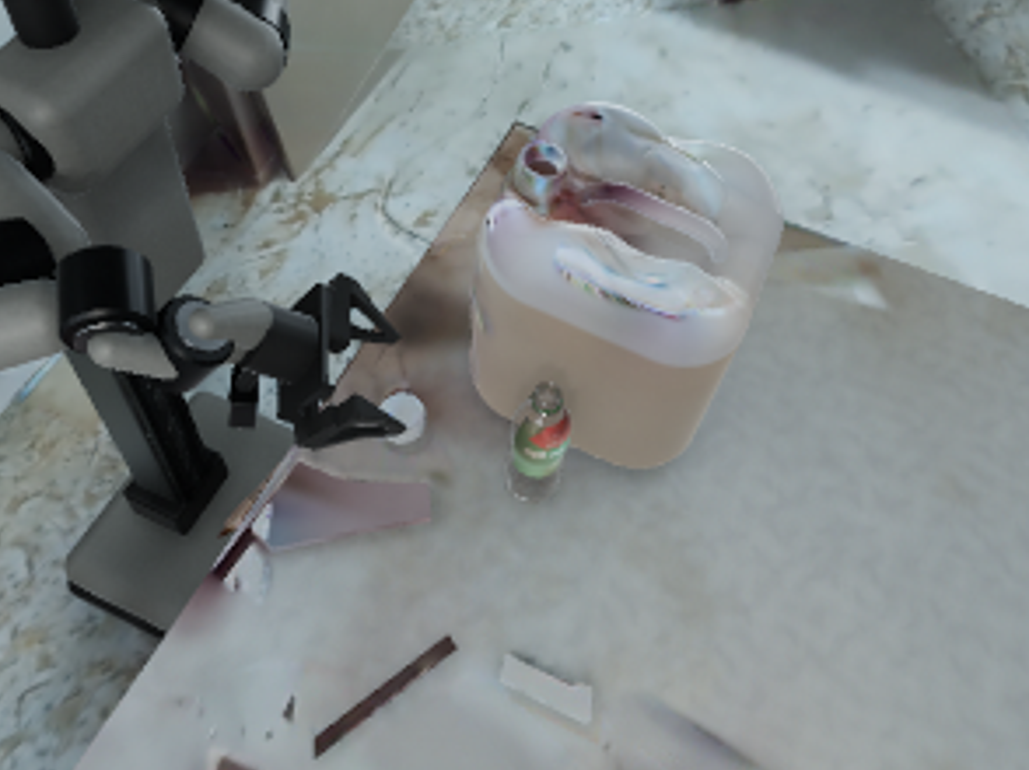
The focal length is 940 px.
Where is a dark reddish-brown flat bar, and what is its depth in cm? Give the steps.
Position in the image: (393, 691)
Opposite edges: (315, 748), (453, 640)
Span in the image = √((453 - 315)² + (748 - 640)²) = 175 px
Physical span ≈ 16.4 cm
Depth = focal length × physical span / span in the image = 940 × 16.4 / 175 = 88.1 cm
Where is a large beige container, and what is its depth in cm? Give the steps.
Position in the image: (624, 292)
Opposite edges: (481, 224), (742, 335)
Span in the image = √((742 - 481)² + (335 - 224)²) = 284 px
Physical span ≈ 27.1 cm
Depth = focal length × physical span / span in the image = 940 × 27.1 / 284 = 89.7 cm
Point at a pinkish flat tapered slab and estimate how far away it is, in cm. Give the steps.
Position in the image: (341, 502)
Opposite edges: (262, 512), (413, 483)
Span in the image = √((413 - 262)² + (512 - 483)²) = 154 px
Physical span ≈ 16.5 cm
Depth = focal length × physical span / span in the image = 940 × 16.5 / 154 = 100.7 cm
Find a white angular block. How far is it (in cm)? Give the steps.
Position in the image: (565, 691)
Opposite edges: (504, 664), (591, 707)
Span in the image = √((591 - 504)² + (707 - 664)²) = 97 px
Physical span ≈ 9.3 cm
Depth = focal length × physical span / span in the image = 940 × 9.3 / 97 = 90.1 cm
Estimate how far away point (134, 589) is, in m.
1.771
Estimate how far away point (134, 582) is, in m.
1.778
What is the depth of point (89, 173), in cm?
94.6
